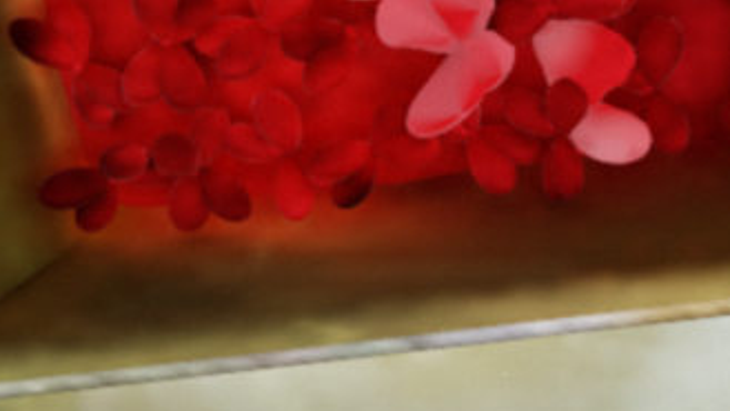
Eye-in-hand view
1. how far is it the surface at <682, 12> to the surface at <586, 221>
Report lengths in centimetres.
20.1
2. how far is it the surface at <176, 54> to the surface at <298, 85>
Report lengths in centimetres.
10.0
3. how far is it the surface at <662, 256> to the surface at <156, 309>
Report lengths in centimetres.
34.4
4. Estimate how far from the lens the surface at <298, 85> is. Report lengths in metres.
0.799
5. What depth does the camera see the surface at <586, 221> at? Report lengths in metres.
0.671
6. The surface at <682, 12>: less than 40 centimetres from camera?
no
